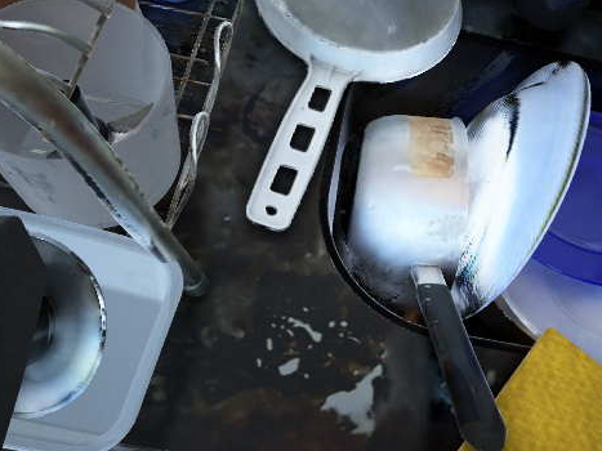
> Is the dish drying rack @ (53, 125) left or right of the gripper, and by how much? [m] Just the number. Positive means right.
-0.119
> Is the upright white plate @ (549, 139) left or right of the gripper, and by how much? [m] Just the number. Positive means right.
0.130
> Is the metal pot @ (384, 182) left or right of the gripper, and by how much? [m] Just the number. Use signs: + is right.
0.012
> Is the spot at (255, 281) left or right of the gripper, and by how much? [m] Just the number. Count right as positive.
-0.075
> Is the spot at (404, 239) left or right of the gripper, and by how much? [m] Just the number. Positive means right.
0.026
> Is the spot at (393, 441) left or right of the gripper, and by how much? [m] Just the number. Positive means right.
0.016
> The spot at (255, 281) is how far from the camera? [m] Just the number.
0.421
> How far are the tips of the gripper jaws from the pan @ (351, 13)? [m] Just the number.
0.404
